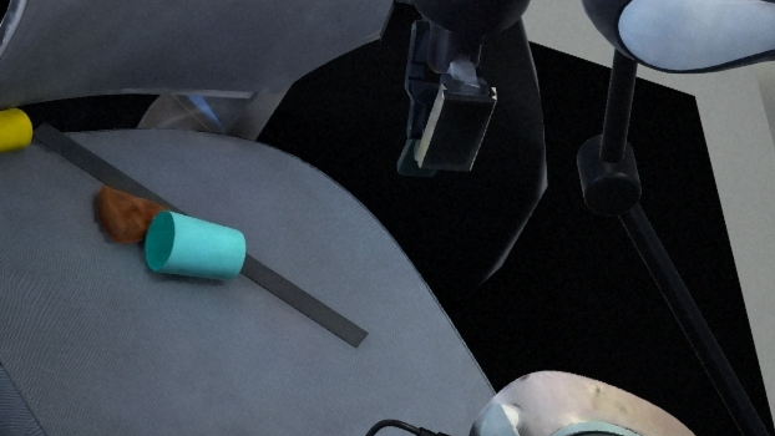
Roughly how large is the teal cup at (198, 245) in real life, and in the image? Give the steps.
Physical span ~ 7.9 cm
Edges: (145, 239), (245, 251)
Span in the image = sqrt((245 - 145)**2 + (251 - 239)**2) = 101 px
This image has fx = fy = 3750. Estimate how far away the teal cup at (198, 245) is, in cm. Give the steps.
Depth = focal length * physical span / span in the image = 3750 * 7.9 / 101 = 293.3 cm
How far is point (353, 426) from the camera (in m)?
2.89
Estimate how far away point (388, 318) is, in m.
3.02
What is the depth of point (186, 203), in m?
3.01
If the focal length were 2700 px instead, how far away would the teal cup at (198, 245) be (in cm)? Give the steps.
Depth = focal length * physical span / span in the image = 2700 * 7.9 / 101 = 211.2 cm
